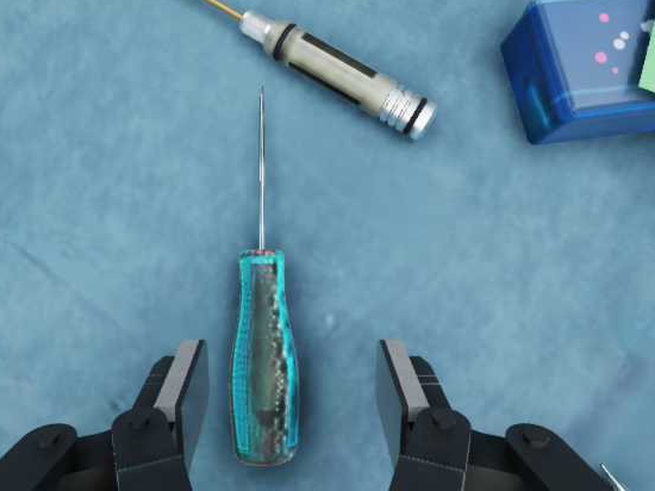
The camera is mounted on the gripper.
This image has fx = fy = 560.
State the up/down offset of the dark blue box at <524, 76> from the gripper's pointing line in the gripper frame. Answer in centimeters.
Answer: 8.5 cm up
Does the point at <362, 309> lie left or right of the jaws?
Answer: right
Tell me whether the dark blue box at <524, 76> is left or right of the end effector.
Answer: right
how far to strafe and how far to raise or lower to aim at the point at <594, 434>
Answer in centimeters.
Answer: 12.0 cm to the right and 5.3 cm down
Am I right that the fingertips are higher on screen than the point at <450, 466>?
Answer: yes
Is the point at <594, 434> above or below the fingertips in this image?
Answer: below
